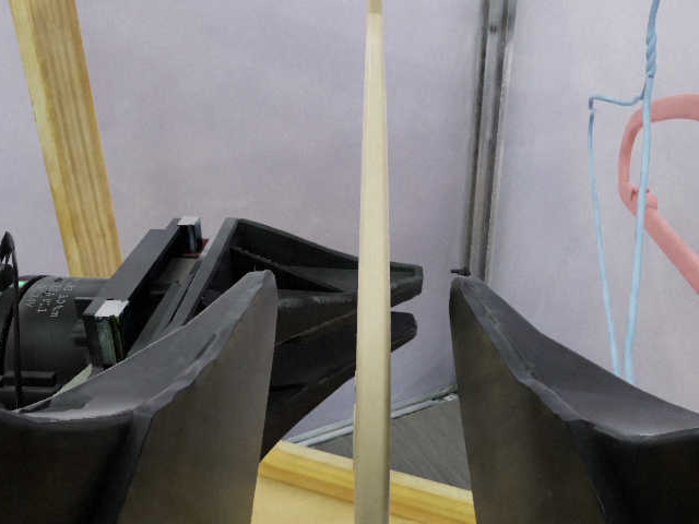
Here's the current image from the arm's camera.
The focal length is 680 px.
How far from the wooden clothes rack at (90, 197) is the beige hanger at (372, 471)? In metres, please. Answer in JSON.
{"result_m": 0.477}
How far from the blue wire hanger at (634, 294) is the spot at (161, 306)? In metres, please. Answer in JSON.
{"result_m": 0.191}
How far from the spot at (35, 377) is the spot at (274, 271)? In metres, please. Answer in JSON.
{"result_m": 0.087}
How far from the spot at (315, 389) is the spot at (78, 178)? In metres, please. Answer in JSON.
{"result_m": 0.361}
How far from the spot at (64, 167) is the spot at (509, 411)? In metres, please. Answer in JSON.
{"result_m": 0.488}
